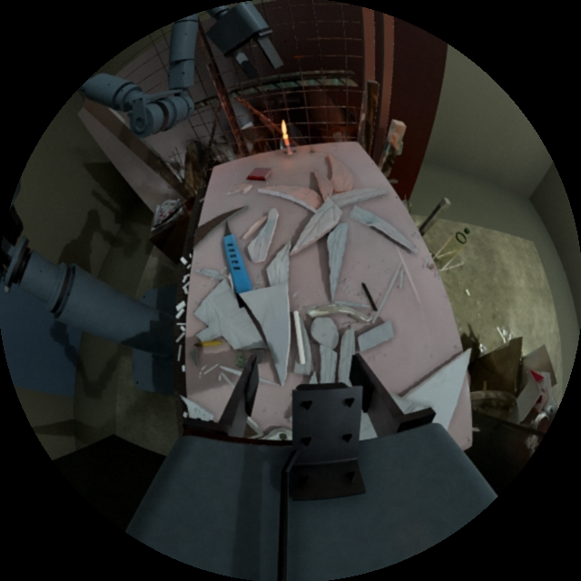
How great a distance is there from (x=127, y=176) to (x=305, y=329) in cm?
166.0

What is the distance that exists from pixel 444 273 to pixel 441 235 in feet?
1.070

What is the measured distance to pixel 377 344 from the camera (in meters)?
0.265

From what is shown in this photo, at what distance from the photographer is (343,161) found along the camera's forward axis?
0.457 metres

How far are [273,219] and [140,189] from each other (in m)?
1.482

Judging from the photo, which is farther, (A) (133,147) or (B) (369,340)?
(A) (133,147)

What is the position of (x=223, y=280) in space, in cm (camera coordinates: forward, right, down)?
(33.8, -11.6, -1.7)

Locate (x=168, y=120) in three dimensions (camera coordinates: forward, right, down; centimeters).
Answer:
(22.7, -22.4, -31.3)

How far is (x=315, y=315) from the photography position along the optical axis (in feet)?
0.976

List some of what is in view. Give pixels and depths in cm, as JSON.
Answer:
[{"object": "leaf-shaped cutout", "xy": [321, 224], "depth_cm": 35.0}, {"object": "orange-brown leaf-shaped fragment", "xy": [340, 183], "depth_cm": 40.5}]

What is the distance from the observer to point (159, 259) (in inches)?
55.44

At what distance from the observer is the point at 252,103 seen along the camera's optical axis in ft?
2.122

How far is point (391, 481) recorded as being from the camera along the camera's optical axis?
47mm

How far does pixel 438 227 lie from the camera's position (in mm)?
1163

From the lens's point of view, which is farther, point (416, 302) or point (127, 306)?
point (127, 306)

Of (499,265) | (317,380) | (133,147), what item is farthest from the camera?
(499,265)

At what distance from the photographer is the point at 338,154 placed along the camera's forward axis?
0.473 meters

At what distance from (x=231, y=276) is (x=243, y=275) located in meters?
0.023
